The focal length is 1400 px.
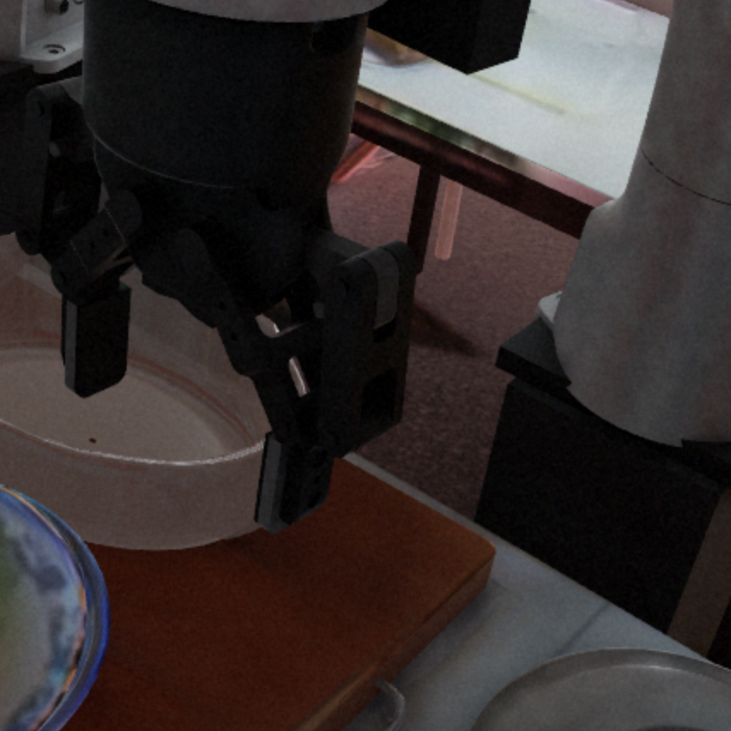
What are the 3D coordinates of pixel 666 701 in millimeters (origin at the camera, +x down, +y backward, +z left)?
(144, -591, -130)

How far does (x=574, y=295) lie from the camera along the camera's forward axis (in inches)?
32.31

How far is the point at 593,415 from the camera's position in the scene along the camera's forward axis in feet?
2.643

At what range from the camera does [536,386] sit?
2.698 ft

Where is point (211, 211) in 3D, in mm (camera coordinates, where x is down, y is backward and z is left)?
(-43, -401, 43)

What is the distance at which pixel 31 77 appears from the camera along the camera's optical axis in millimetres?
1054

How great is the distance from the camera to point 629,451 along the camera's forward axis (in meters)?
0.788

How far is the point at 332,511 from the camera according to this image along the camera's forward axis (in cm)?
66.7

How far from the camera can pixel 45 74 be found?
3.492 feet

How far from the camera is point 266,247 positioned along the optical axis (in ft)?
1.283

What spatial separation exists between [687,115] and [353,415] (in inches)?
15.08

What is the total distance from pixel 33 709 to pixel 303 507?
141 millimetres

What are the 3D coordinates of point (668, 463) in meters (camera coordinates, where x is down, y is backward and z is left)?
(0.055, -0.780, -0.169)

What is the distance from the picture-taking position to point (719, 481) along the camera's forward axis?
770 millimetres
